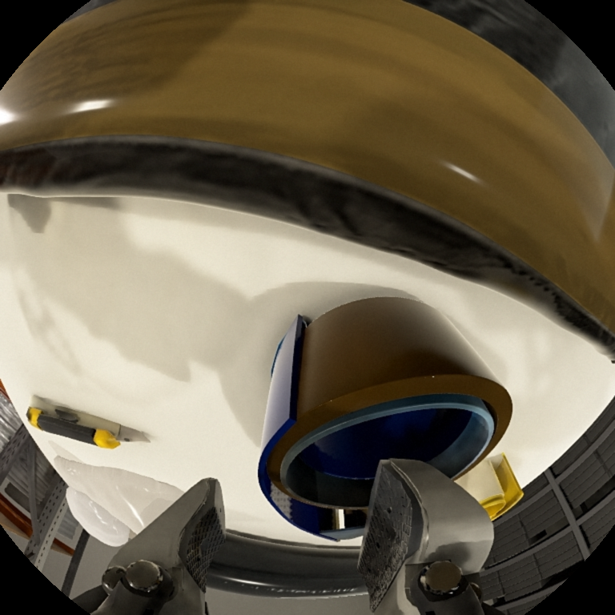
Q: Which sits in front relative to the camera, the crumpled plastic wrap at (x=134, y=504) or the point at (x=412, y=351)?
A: The point at (x=412, y=351) is closest.
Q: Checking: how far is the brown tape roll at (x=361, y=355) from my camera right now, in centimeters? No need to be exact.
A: Roughly 7 cm.
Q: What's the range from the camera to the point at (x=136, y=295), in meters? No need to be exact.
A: Roughly 0.11 m.
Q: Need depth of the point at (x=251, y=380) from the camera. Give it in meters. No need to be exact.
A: Roughly 0.13 m from the viewpoint.
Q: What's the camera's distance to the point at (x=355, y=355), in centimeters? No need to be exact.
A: Somewhere near 7 cm.
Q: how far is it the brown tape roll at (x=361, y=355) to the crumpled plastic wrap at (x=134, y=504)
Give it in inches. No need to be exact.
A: They're about 11 in apart.
